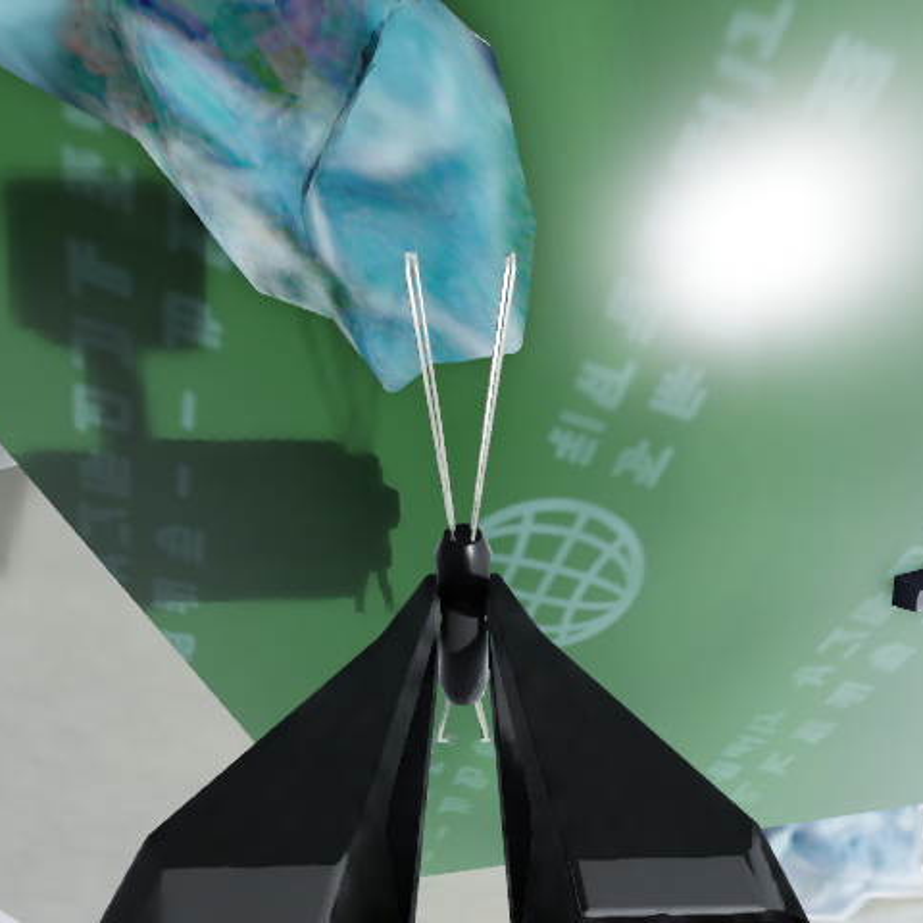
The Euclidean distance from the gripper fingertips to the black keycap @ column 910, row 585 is 19.5 centimeters.
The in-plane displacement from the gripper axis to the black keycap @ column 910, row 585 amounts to 18.4 centimeters to the right and 4.3 centimeters down.
